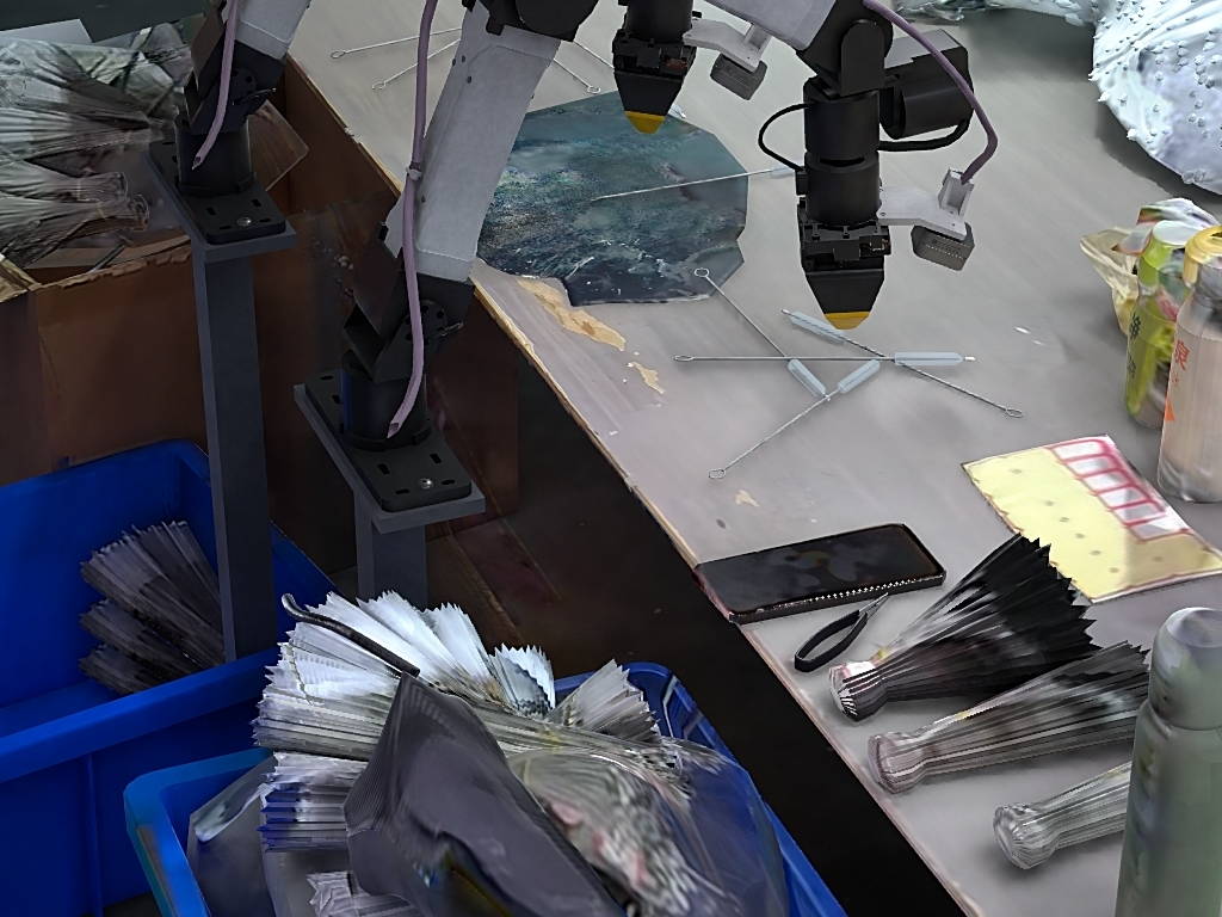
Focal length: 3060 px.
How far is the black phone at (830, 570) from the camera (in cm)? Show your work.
Physical size ~ 16.7 cm
Edge pixels: (706, 595), (929, 551)
Size in pixels = sqrt((929 - 706)**2 + (595 - 551)**2) = 227 px
Depth = focal length * physical size / size in pixels = 3060 * 16.7 / 227 = 225.1 cm
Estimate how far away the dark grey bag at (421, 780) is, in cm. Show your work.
Physical size ~ 11.6 cm
Edge pixels: (347, 836), (489, 730)
Size in pixels = sqrt((489 - 347)**2 + (836 - 730)**2) = 177 px
Depth = focal length * physical size / size in pixels = 3060 * 11.6 / 177 = 200.5 cm
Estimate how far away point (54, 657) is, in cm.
317.4
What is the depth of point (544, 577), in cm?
338.9
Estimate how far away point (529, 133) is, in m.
2.783
